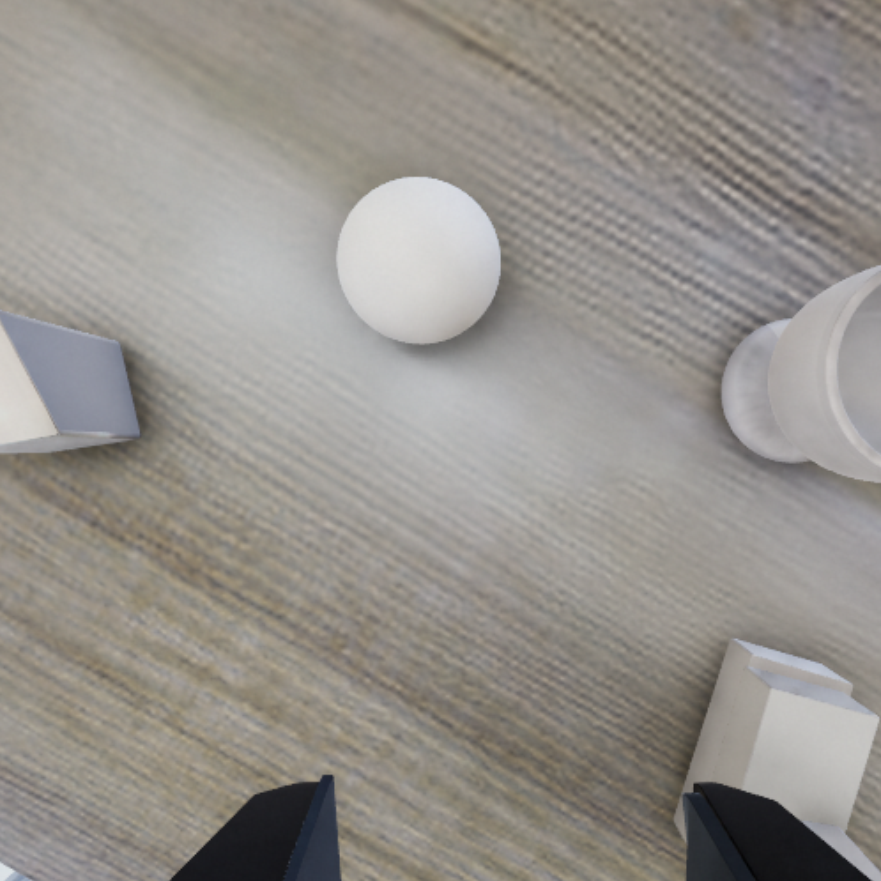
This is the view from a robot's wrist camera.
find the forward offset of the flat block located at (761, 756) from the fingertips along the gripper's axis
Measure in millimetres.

53

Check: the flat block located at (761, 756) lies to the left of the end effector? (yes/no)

No

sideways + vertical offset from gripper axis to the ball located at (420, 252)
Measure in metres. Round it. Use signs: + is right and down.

-0.02, -0.11

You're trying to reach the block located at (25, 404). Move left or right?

left

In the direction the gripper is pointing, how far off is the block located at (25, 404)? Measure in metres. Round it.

0.05

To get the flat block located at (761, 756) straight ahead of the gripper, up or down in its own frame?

down

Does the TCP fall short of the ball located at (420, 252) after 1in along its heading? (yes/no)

Yes

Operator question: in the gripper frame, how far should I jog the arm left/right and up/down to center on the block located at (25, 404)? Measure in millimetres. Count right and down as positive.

-116, -75

